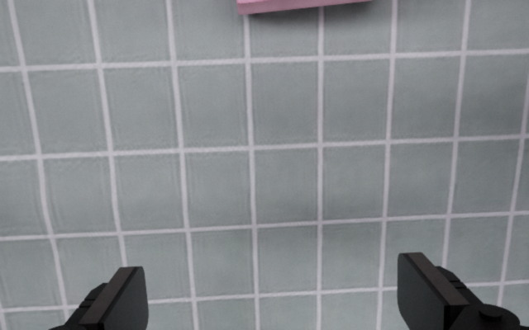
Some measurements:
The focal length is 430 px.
end effector to point (97,278) axial - 4.0 in
point (90,285) left-right relation to gripper - left
forward reach from the fingertips to point (90,285) - 4.0 in
point (97,278) lateral offset from the gripper axis - left 4.0 in
